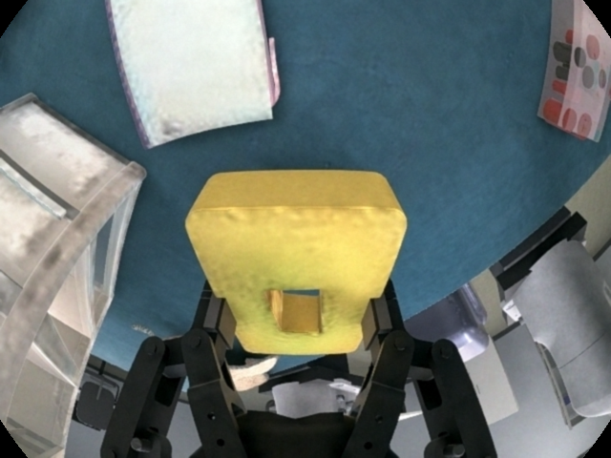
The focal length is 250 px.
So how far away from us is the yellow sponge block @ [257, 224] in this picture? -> about 0.071 m
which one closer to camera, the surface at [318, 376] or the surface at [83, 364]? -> the surface at [83, 364]
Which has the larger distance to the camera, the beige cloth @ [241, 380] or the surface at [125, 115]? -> the beige cloth @ [241, 380]
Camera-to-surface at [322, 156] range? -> about 0.154 m
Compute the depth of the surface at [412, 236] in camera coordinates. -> about 0.204 m
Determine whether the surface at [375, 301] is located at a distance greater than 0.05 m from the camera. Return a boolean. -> true
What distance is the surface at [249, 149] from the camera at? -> about 0.147 m
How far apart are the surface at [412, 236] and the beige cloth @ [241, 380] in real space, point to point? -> about 0.359 m
